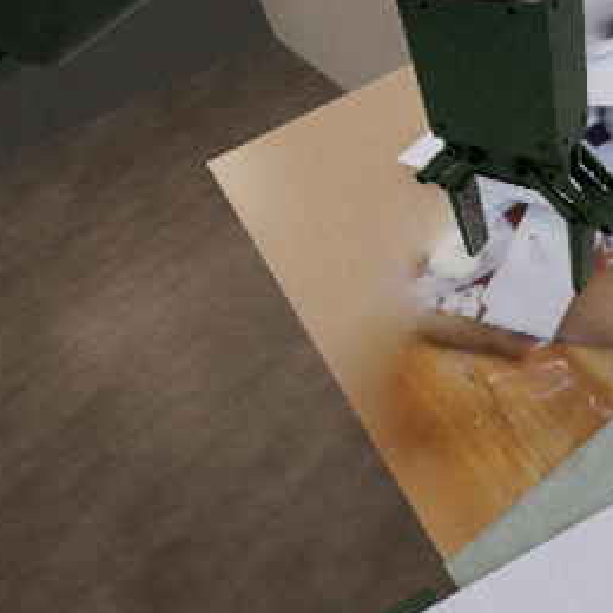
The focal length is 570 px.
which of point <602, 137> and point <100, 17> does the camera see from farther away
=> point <602, 137>
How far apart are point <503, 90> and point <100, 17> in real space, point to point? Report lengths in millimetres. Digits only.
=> 190
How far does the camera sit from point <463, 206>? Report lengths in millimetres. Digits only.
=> 394
